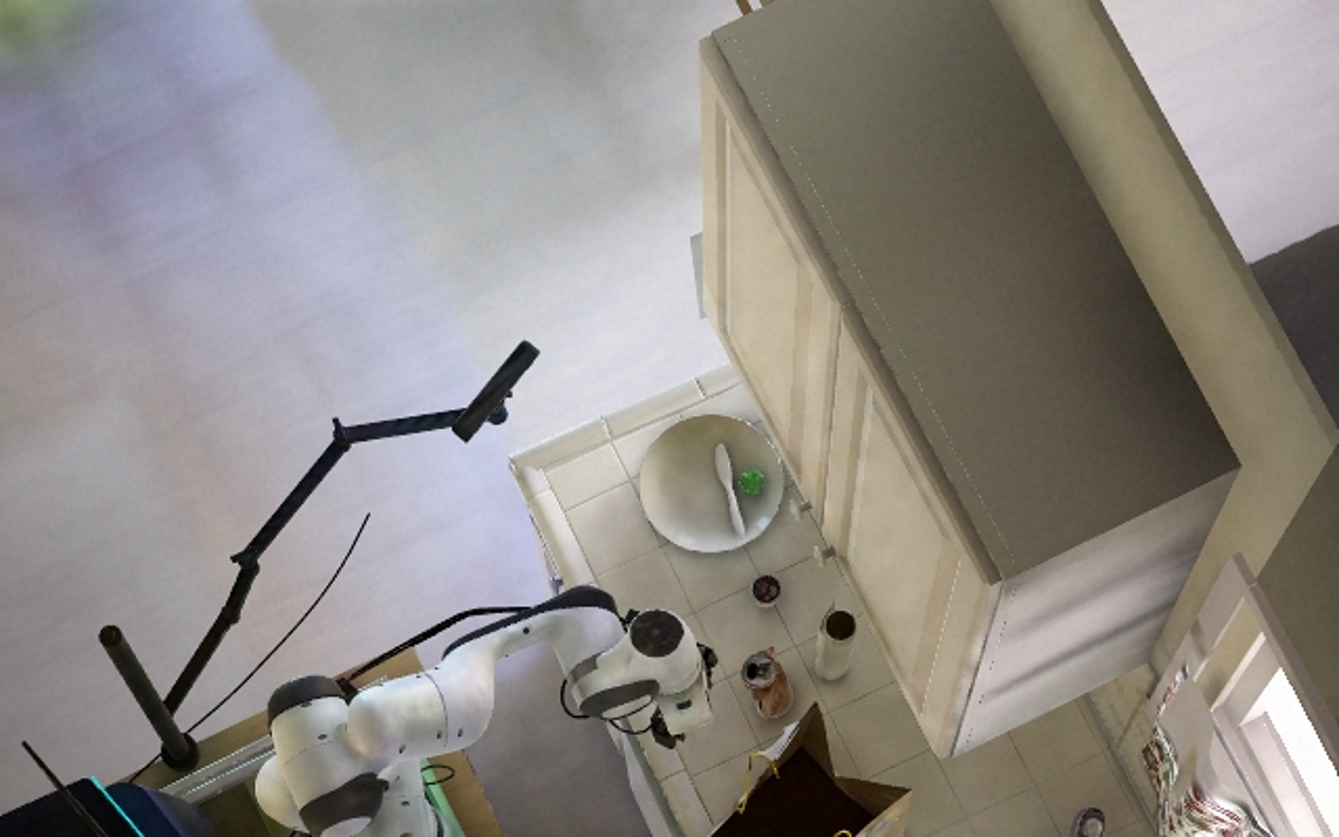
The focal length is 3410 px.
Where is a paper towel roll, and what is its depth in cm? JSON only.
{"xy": [844, 626], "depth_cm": 485.3}
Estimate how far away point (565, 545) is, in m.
5.07
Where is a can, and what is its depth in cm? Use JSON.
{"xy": [777, 691], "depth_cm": 494.9}
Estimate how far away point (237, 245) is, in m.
6.22
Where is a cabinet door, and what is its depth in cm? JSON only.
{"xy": [883, 522], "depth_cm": 406.1}
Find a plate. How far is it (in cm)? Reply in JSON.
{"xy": [666, 469], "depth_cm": 509.5}
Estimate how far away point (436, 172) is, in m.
6.26
